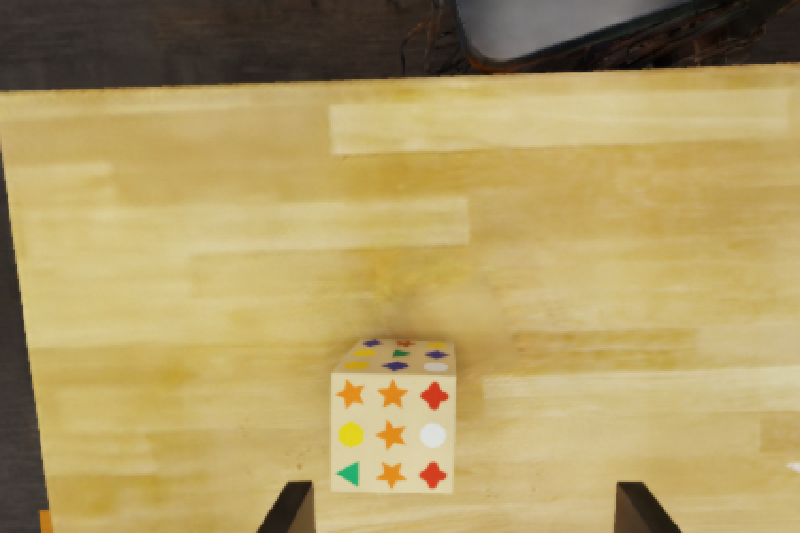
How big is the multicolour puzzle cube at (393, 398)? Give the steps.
Real size ≈ 7.6 cm
Endpoints: (393, 339), (393, 492)
Size in pixels = 492 - 339 = 153 px
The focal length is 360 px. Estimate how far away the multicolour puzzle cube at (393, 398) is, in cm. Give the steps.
Distance from the camera = focal length × real size / size in pixels = 360 × 7.6 / 153 = 17.9 cm
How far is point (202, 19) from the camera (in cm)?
89.8
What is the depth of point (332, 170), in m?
0.209
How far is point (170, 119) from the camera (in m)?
0.207
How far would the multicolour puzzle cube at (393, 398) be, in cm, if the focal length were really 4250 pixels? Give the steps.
Distance from the camera = focal length × real size / size in pixels = 4250 × 7.6 / 153 = 211.1 cm
